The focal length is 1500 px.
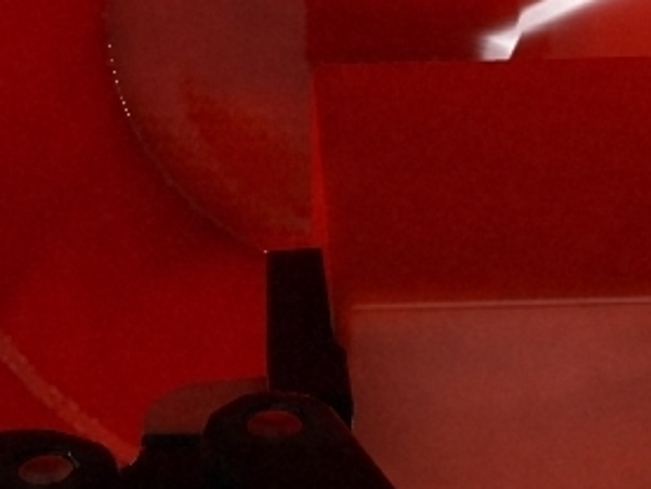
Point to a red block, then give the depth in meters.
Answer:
[614,362], 0.145 meters

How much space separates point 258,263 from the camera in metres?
0.235

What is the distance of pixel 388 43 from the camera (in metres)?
0.213

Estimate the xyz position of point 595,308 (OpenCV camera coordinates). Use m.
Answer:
(0.025, 0.006, 0.141)

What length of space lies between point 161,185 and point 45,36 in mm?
36

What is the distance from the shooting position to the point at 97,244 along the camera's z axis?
21.6 cm

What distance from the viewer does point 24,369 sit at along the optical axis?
20.4cm

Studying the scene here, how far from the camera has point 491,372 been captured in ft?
0.474

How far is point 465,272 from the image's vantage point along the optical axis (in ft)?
0.466

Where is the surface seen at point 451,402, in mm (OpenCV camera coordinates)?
(12, 15, 147)

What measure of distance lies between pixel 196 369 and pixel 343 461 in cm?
10.9

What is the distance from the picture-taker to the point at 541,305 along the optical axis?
0.460 feet

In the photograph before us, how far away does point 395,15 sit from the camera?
0.691 feet
